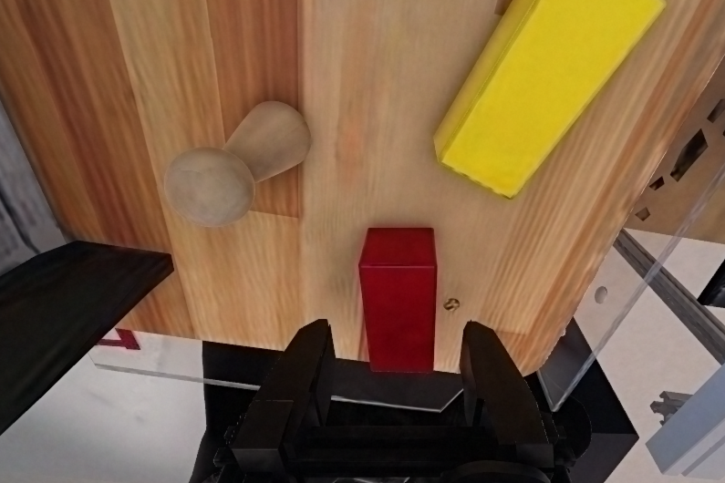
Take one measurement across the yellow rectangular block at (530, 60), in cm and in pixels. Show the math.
Actual span ≈ 3.7 cm
Edges: (493, 31), (587, 106)
Span in the image = sqrt((587 - 493)^2 + (106 - 31)^2) = 120 px
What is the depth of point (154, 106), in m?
0.124
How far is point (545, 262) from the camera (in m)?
0.159
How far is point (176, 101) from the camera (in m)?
0.123
